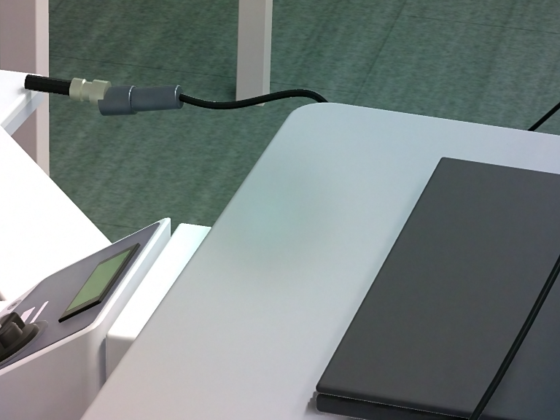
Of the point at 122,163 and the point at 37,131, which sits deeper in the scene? That's the point at 122,163.
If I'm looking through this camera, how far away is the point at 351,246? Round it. Depth: 1.8m.
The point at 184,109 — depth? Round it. It's roughly 3.9m from the lens.
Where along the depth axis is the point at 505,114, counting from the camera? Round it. 3.9m, roughly.
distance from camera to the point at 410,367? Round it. Maybe 1.6m.
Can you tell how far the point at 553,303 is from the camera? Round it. I'd estimate 1.7m.
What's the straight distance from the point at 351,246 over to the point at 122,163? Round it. It's about 1.9m.
